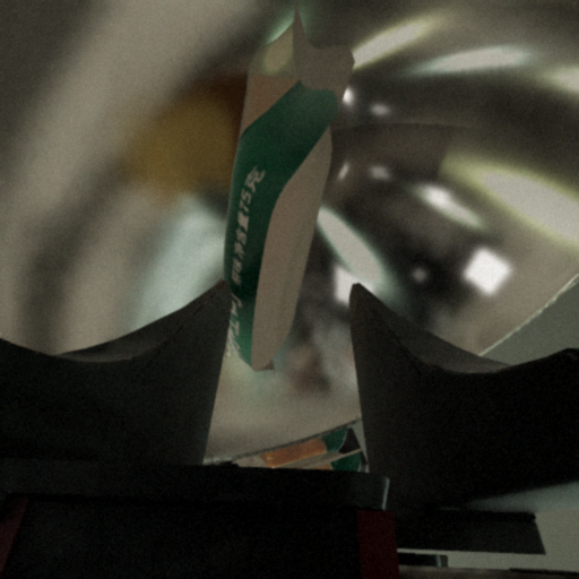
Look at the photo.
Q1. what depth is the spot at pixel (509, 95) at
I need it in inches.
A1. roughly 7.0 inches

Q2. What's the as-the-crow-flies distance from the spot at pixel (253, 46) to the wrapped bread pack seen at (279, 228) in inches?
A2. roughly 4.3 inches

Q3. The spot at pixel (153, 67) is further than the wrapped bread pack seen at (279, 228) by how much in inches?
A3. roughly 1.5 inches

